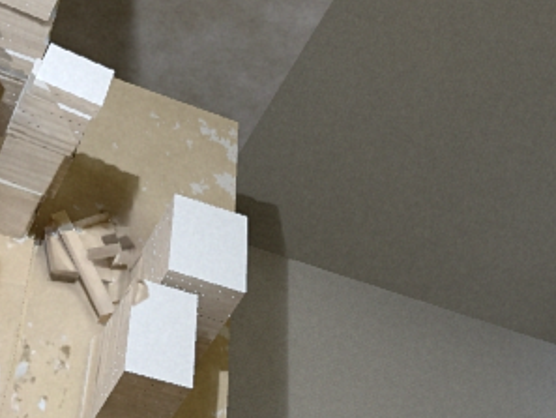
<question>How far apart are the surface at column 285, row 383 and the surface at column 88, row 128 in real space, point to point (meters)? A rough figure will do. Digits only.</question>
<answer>1.1</answer>
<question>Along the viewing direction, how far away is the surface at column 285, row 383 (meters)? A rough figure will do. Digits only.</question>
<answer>3.5</answer>
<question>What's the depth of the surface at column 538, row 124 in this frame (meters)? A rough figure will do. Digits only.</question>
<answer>3.5</answer>
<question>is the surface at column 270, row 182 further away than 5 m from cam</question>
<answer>nope</answer>
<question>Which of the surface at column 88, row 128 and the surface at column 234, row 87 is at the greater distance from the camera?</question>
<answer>surface at column 234, row 87</answer>
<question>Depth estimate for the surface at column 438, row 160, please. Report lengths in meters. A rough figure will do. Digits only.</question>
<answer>3.6</answer>
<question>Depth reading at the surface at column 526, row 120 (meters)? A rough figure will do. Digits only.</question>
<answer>3.4</answer>
